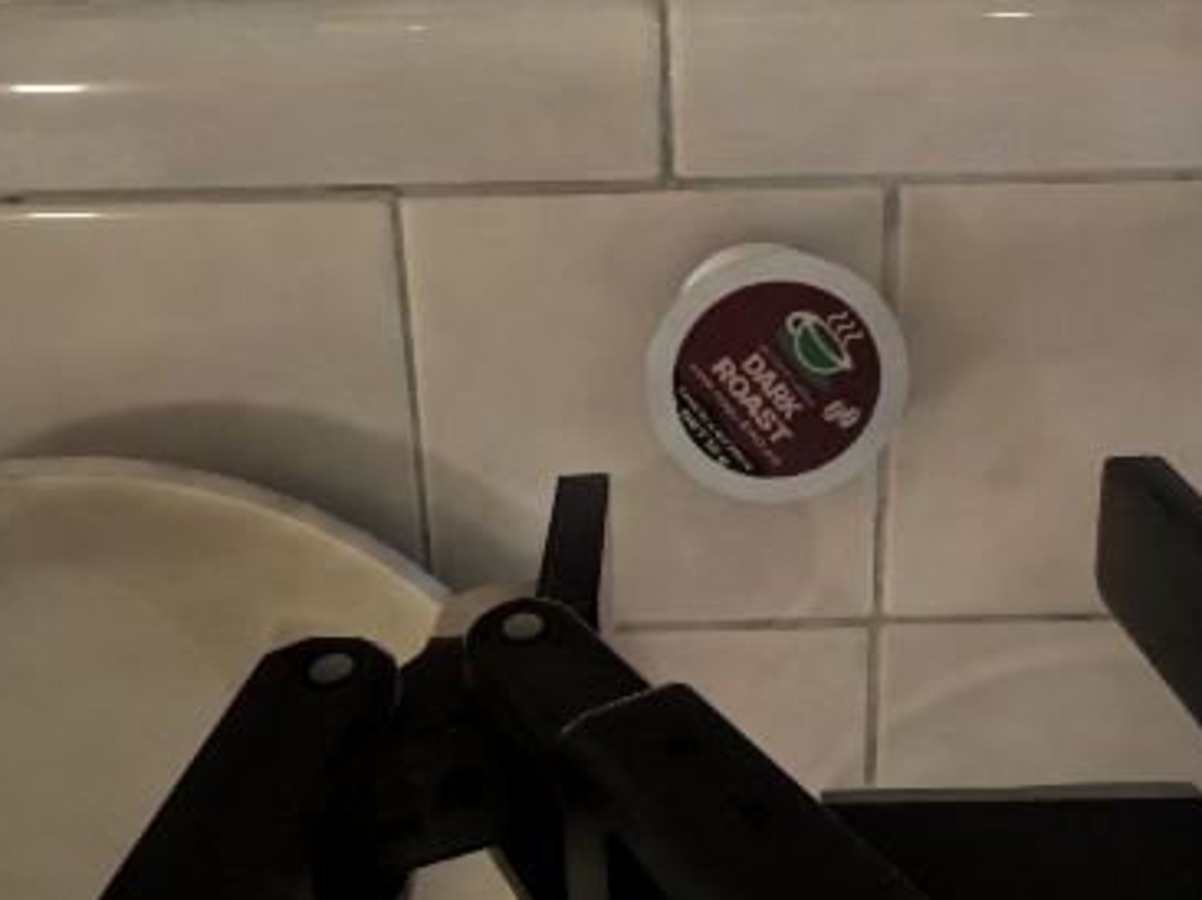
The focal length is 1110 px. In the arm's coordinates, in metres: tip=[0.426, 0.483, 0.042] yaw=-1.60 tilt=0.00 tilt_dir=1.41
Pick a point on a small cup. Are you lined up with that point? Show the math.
Small cup: at (770, 336)
Where the gripper would land: (798, 391)
Gap right in the image ≈ -0.005 m
Gap up in the image ≈ 0.012 m
Image right, in the arm's axes = (cos(yaw), sin(yaw)) = (cos(-1.60), sin(-1.60)) = (-0.029, -1.000)
Image up, in the arm's axes = (-sin(yaw), cos(yaw)) = (1.000, -0.029)
Move = gap right × image right + gap up × image up = -0.005 × (-0.029, -1.000) + 0.012 × (1.000, -0.029) = (0.012, 0.005) m
Goal = tip + move = (0.426, 0.483) + (0.012, 0.005) = (0.438, 0.488) m
Length of the move = √(0.012² + 0.005²) = 0.013 m
Lined up (within 0.02 m)? 0.013 < 0.02, so yes
